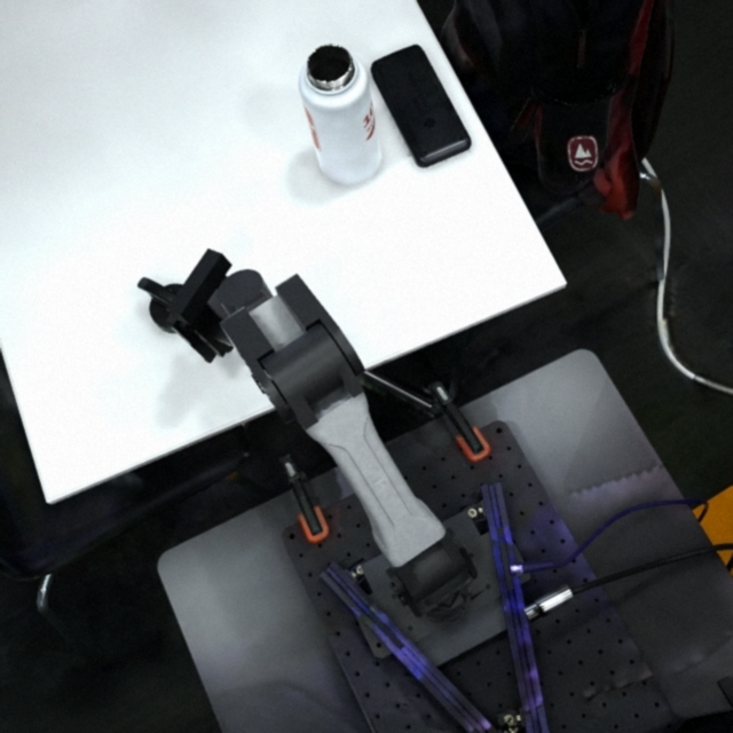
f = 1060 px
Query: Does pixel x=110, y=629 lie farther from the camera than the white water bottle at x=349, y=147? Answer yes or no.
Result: yes
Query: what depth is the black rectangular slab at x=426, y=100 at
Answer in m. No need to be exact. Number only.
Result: 1.5
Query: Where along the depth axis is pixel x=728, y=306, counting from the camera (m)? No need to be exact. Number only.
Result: 2.2
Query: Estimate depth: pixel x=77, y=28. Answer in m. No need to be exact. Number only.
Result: 1.7
